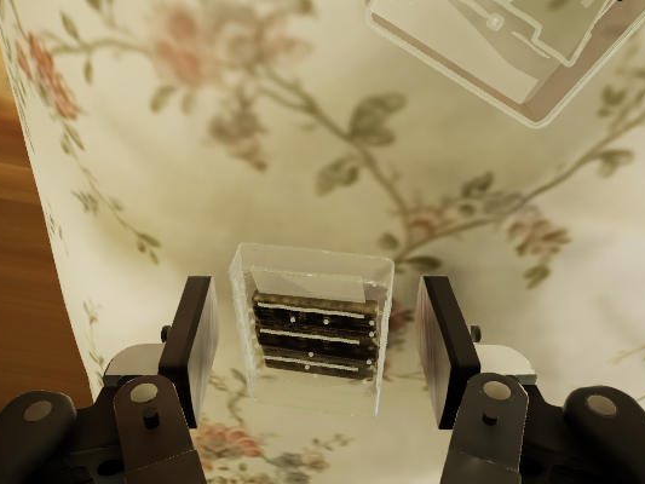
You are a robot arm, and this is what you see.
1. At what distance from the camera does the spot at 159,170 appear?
around 14.2 cm
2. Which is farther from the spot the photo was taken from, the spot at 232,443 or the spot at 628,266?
the spot at 232,443
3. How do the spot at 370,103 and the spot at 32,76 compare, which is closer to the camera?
the spot at 370,103
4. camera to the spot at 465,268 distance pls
around 15.1 cm
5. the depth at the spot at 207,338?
around 13.7 cm
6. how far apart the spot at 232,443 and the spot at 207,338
around 11.2 cm
